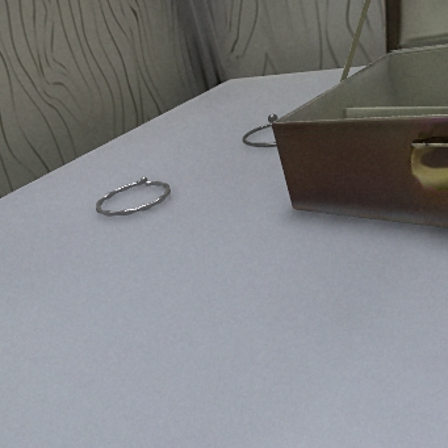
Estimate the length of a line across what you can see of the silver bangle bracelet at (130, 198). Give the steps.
Actual size ≈ 6.3 cm
Endpoints: (99, 212), (166, 183)
Size in the image = √((166 − 99)² + (212 − 183)²) = 73 px
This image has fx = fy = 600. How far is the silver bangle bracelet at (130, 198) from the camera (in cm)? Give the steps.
Distance from the camera = focal length × actual size / size in the image = 600 × 6.3 / 73 = 51.8 cm
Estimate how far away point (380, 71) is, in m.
0.49
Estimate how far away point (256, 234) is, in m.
0.39
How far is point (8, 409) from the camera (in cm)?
28.6
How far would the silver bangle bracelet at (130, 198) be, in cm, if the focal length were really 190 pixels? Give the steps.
Distance from the camera = focal length × actual size / size in the image = 190 × 6.3 / 73 = 16.4 cm
